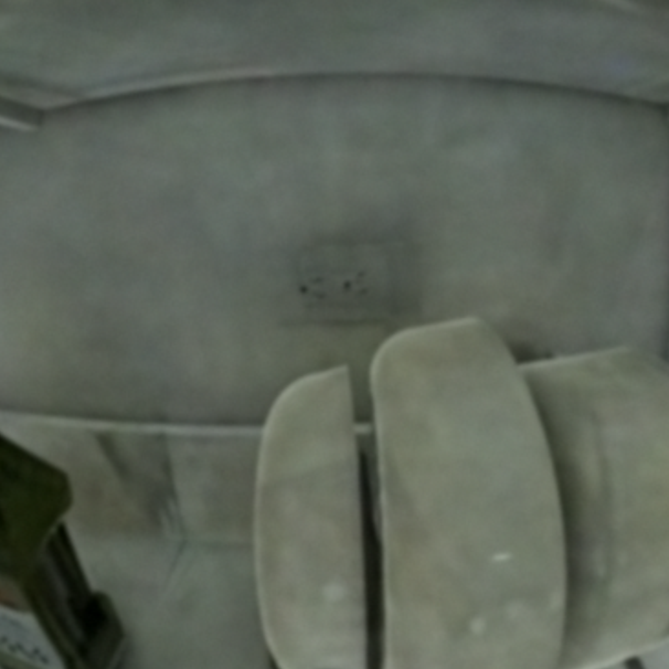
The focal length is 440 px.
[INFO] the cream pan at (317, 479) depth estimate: 21.8cm
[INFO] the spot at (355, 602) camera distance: 18.9cm
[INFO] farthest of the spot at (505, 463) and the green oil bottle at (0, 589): The green oil bottle at (0, 589)
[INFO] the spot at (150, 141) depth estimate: 37.4cm
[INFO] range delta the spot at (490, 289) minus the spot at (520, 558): 28.6cm
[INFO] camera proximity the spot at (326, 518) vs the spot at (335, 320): The spot at (326, 518)
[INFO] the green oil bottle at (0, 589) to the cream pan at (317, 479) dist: 22.1cm
